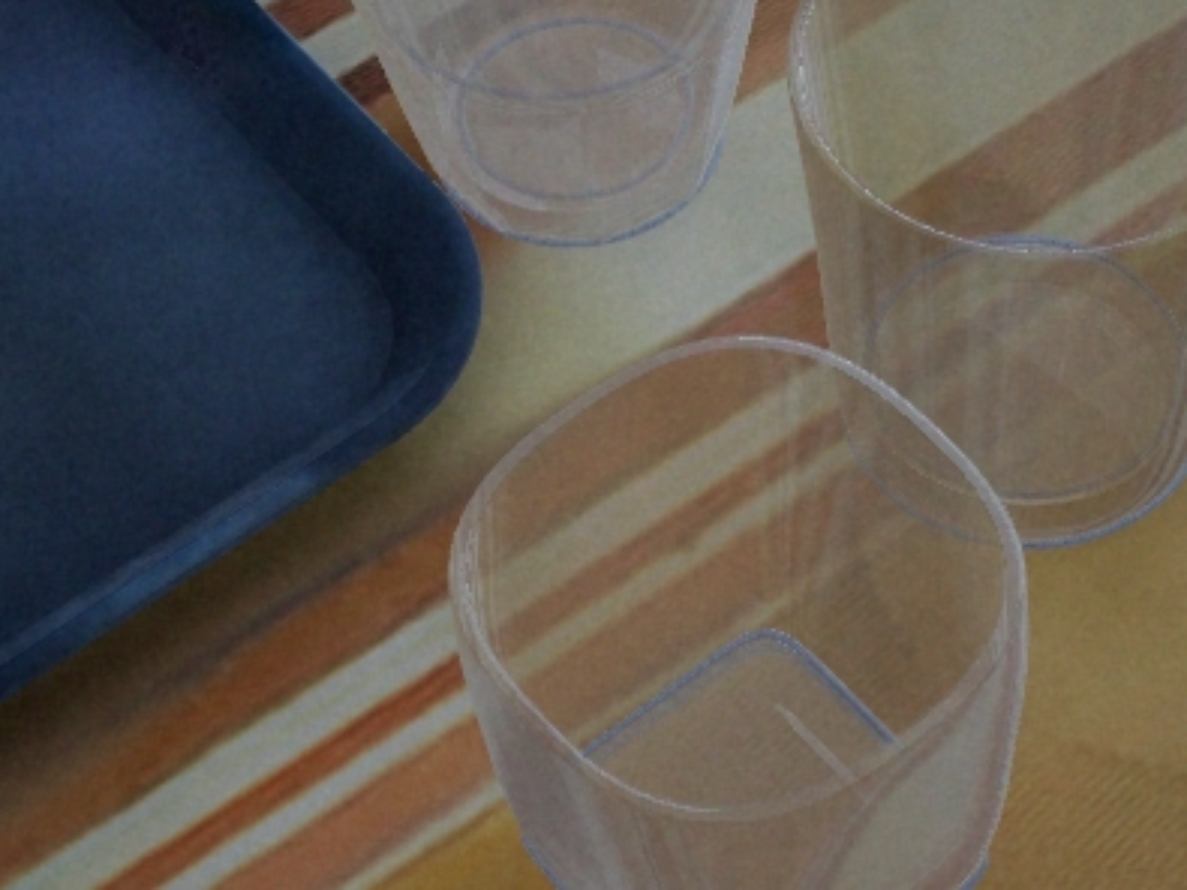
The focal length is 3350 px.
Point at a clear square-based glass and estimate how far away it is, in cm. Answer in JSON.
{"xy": [842, 599], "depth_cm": 47.2}
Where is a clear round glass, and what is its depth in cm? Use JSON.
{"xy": [1089, 269], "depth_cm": 43.8}
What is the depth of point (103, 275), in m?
0.54
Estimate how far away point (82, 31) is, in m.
0.57
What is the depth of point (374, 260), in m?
0.54
